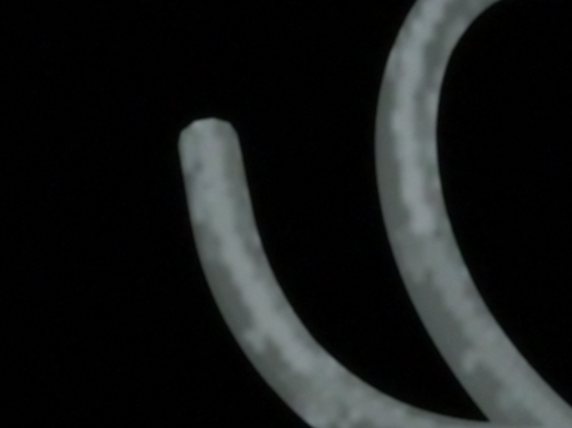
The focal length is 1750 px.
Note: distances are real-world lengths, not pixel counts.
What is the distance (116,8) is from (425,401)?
0.303ft

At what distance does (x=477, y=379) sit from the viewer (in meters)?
0.229

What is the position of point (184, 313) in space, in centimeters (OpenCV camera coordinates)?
(-1.4, 1.4, 24.9)

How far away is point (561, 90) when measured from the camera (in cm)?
26.9

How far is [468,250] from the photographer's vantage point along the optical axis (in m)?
0.252

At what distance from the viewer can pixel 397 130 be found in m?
0.255

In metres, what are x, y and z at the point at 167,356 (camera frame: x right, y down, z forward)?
(-0.016, 0.020, 0.244)

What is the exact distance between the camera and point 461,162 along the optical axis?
262 millimetres

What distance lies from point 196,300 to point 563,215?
55 mm

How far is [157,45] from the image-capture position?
0.929 feet

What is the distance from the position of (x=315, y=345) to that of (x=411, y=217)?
24 mm

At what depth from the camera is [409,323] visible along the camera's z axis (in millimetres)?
244

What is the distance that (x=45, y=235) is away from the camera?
260 mm

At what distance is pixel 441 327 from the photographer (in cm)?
23.4

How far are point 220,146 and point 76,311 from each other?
3.2 cm

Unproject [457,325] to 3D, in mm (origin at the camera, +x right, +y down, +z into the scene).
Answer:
(23, 15, 233)
